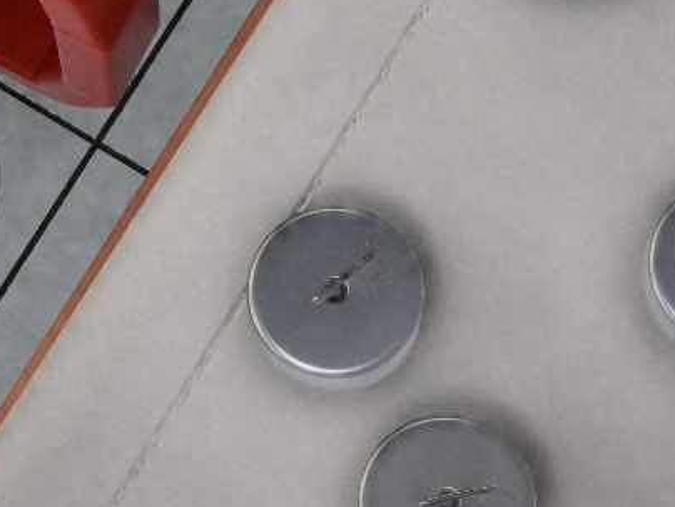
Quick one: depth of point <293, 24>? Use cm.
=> 51.1
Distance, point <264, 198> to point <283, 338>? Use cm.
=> 2.8
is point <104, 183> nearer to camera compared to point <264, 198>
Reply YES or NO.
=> NO
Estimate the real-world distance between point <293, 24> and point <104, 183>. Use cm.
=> 96.9
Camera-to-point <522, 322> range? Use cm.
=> 50.2
